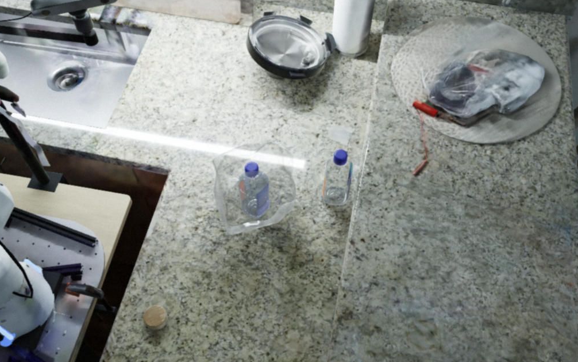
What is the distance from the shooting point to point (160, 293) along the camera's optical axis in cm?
131.7

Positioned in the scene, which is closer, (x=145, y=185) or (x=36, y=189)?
(x=36, y=189)

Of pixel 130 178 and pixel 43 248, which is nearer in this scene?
pixel 43 248

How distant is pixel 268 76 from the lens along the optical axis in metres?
1.655

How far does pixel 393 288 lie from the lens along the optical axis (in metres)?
1.199

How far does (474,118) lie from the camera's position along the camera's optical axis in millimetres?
1423

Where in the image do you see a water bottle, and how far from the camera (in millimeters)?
(339, 174), 1319 millimeters

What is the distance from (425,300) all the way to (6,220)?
2.688ft

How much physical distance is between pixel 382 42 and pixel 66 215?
93.7 cm

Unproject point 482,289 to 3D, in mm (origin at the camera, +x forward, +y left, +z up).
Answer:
(1198, -396, -222)

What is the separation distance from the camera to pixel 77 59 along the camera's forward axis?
6.301ft

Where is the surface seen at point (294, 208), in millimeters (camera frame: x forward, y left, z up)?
(1431, -13, -68)

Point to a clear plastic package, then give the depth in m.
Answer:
(517, 80), 1.439 m

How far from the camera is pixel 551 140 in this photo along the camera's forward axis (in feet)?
4.577

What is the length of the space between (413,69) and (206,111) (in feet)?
1.836

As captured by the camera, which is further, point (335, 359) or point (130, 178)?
point (130, 178)

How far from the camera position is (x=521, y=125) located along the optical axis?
141.1 centimetres

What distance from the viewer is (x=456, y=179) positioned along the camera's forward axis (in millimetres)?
1337

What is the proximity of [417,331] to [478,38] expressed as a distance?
83.2 centimetres
